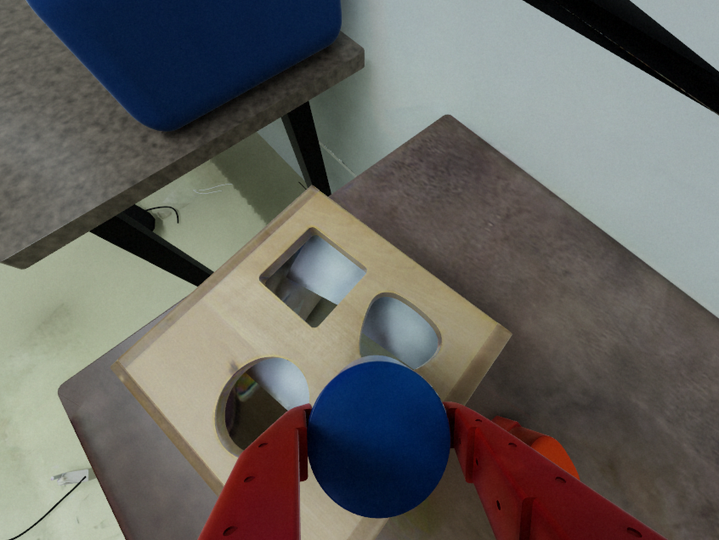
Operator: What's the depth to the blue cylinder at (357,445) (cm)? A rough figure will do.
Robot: 6 cm.
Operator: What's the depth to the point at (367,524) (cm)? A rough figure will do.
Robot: 10 cm.
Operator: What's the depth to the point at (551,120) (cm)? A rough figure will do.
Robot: 29 cm.
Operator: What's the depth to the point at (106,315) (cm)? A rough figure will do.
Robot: 108 cm.
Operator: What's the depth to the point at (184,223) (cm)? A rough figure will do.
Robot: 122 cm.
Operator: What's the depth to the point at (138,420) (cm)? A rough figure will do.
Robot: 25 cm.
